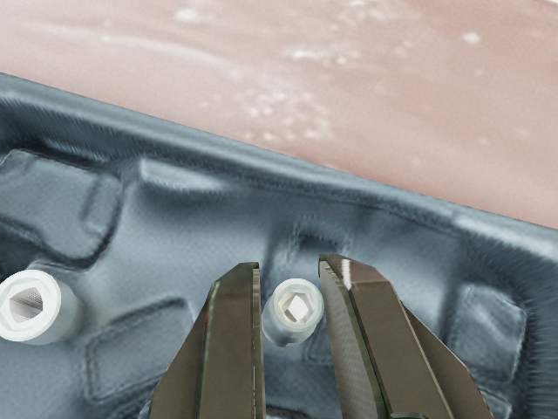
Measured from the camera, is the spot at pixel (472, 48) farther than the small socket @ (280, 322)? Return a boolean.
true
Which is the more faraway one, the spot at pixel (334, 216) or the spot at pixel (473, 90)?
the spot at pixel (473, 90)
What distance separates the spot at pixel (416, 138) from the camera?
15.1 cm
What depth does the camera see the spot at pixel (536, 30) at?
17.0 cm
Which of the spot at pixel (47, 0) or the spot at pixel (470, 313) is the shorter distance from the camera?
the spot at pixel (470, 313)
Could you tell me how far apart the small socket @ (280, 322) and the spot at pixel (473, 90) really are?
11.4 cm
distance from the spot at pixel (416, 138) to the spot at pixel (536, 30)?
6.8 cm
